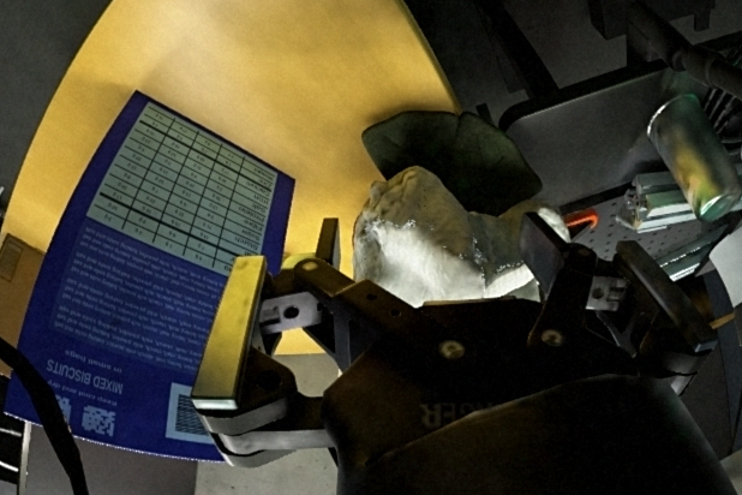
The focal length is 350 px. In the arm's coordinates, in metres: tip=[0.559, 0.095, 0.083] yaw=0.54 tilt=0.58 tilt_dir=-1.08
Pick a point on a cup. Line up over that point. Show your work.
Cup: at (693, 157)
Going straight down, the gripper lands at: (412, 92)
Offset right in the image ≈ 0.220 m
Offset up in the image ≈ 0.008 m (as if seen from straight overhead; perspective puts the point's pixel below the landing spot)
Image right, in the arm's axes = (cos(yaw), sin(yaw)) = (cos(0.54), sin(0.54)) = (0.858, 0.514)
Image up, in the arm's axes = (-sin(yaw), cos(yaw)) = (-0.514, 0.858)
Move = offset right × image right + offset up × image up = 0.220 × (0.858, 0.514) + 0.008 × (-0.514, 0.858) = (0.185, 0.120) m
Target = tip + move = (0.559, 0.095) + (0.185, 0.120) = (0.744, 0.215) m
Length of the move = √(0.185² + 0.120²) = 0.221 m
Lined up before the move (within 0.02 m)? 0.221 ≥ 0.02, so no
